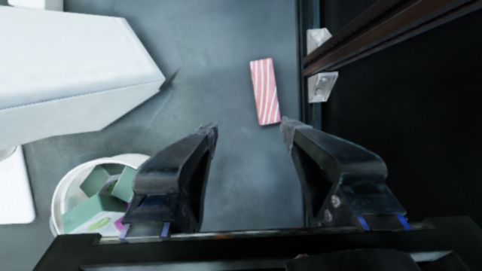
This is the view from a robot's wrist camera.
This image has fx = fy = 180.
<question>Should the hand be moved left or right to match up with the red striped block at <266, 76>? Tell me briefly.</question>
<answer>Right for the red striped block at <266, 76>.</answer>
<question>How far apart sideways are the gripper tips and the surface at <20, 159>, and in what direction? Tell me briefly.</question>
<answer>11 inches left to line up with the surface at <20, 159>.</answer>
<question>Which way, and how far, should the hand shift sideways to be centered on the surface at <73, 110>? Tell me briefly.</question>
<answer>Roughly 6 inches left.</answer>
<question>whats the distance to the surface at <22, 187> from the gripper fingers
Answer in a sentence.</question>
<answer>Distance is 12 inches.</answer>
<question>How far does the hand need to go straight ahead to be even with the red striped block at <266, 76>? Tell me briefly.</question>
<answer>3 inches in the pointing direction.</answer>
